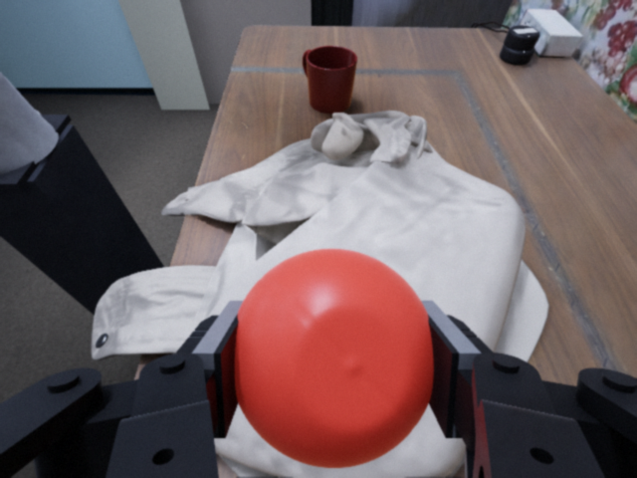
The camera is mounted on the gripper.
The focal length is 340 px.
(1) What's the camera depth reading for the black rounded gadget @ (518, 49), in centimeters? Just the number.
Solution: 70
(2) Compare the depth of the red cup @ (326, 76) and the red ball @ (368, 355); which is closer to the camera?
Solution: red ball
(3) From where this photo was taken, how far away is pixel (296, 182), in centimeters? Just the number.
Solution: 41
(4) which of pixel (463, 349) and pixel (492, 248) does the camera see from farther away
Solution: pixel (492, 248)
(5) Please give distance of pixel (463, 349) from the black rounded gadget @ (518, 49). (in centimeters) Just the number.
Solution: 84
(6) what depth is pixel (533, 149) at
(in centimeters) Just the number.
Solution: 55
